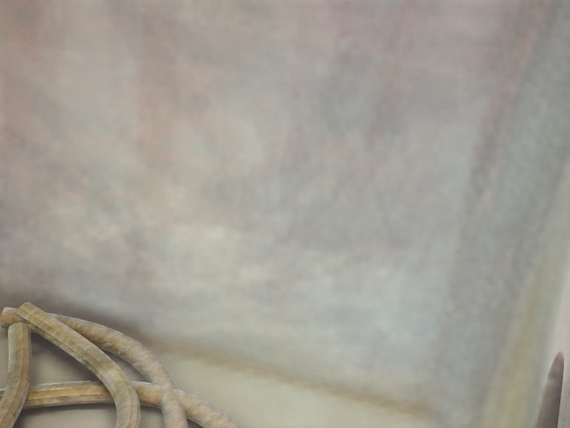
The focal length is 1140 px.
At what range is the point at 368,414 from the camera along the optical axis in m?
0.316

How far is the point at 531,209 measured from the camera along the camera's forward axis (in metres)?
0.259

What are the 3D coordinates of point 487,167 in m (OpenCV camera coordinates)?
(0.047, -0.011, 0.265)

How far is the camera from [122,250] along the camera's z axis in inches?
12.33

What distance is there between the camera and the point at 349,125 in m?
0.269

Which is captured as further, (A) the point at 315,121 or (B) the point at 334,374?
(B) the point at 334,374

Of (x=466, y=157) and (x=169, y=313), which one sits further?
(x=169, y=313)

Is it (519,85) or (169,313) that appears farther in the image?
(169,313)

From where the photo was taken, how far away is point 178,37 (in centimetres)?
26.7

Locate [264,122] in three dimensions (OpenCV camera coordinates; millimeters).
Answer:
(-5, -22, 275)

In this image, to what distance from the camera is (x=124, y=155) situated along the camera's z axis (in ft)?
0.963

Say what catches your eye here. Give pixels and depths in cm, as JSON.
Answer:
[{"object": "tan cords", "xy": [15, 398], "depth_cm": 30.0}]

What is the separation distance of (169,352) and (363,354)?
0.058 meters

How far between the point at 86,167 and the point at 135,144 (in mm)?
18

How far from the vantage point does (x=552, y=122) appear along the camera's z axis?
0.246 meters

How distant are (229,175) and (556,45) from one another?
0.090 metres

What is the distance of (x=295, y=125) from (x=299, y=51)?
2.0 cm

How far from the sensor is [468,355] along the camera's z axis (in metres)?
0.296
